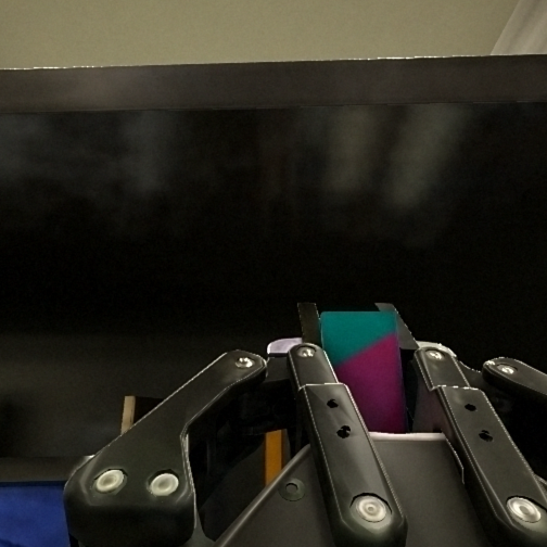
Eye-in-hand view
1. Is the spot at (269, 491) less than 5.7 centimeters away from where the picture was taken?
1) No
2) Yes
1) No
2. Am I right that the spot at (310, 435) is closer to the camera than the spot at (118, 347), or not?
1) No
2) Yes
2) Yes
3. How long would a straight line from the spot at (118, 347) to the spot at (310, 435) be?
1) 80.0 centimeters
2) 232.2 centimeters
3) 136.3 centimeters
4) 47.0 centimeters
4) 47.0 centimeters
